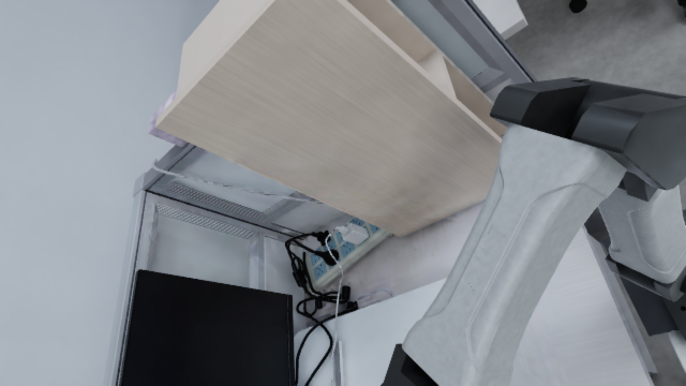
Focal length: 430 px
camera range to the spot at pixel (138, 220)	82.6 cm
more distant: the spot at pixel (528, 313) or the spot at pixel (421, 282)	The spot at pixel (421, 282)
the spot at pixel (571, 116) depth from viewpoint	31.1 cm
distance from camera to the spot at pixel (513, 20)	91.3 cm
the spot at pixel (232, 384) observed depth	71.5 cm
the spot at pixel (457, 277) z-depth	29.5 cm
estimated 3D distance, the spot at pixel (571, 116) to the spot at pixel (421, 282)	58.3 cm
